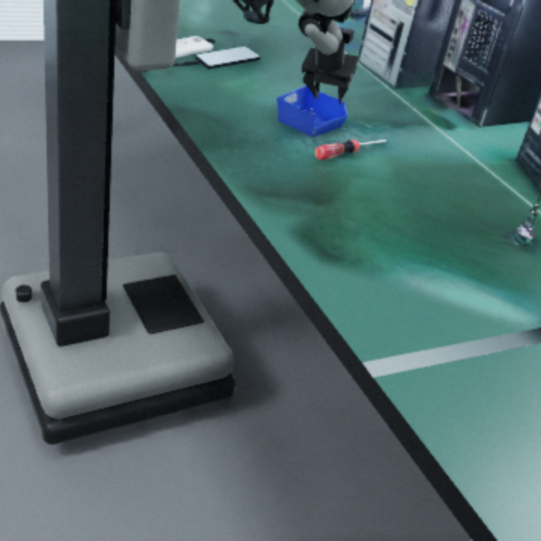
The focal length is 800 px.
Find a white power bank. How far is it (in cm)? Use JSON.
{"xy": [205, 45], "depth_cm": 198.1}
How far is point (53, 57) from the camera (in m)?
1.504
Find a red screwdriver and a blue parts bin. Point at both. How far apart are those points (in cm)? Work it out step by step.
Red screwdriver: at (323, 154), depth ≈ 161.3 cm
Blue parts bin: at (295, 114), depth ≈ 170.5 cm
Offset in the image plane ≈ 11.1 cm
Depth offset = 170.5 - 161.3 = 9.2 cm
Total distance = √(offset in the image plane² + depth offset²) = √(11.1² + 9.2²) = 14.4 cm
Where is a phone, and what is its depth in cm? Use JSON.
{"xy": [236, 54], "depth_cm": 198.1}
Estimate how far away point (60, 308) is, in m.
1.850
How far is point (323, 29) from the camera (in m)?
1.511
